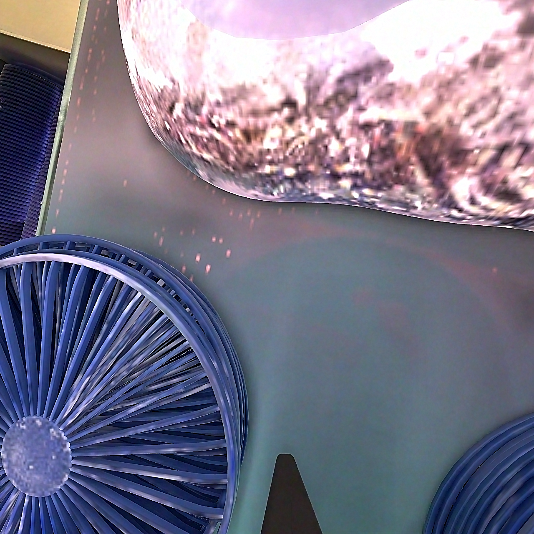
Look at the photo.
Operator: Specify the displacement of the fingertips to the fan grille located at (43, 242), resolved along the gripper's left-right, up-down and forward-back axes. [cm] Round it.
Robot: 10 cm to the left, 5 cm up, 6 cm forward.
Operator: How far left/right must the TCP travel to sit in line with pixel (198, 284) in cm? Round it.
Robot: 4 cm to the left.
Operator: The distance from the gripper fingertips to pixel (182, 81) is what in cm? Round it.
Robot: 13 cm.
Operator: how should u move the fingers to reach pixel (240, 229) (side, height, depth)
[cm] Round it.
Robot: 2 cm to the left, 5 cm up, 8 cm forward.
